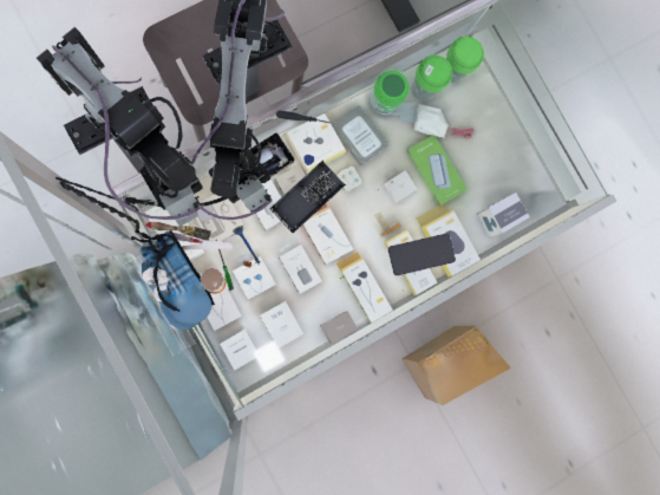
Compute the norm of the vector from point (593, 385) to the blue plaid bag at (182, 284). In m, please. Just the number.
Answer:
1.60
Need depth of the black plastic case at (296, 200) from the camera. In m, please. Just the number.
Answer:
1.88
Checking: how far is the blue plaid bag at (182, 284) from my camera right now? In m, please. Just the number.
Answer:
1.78
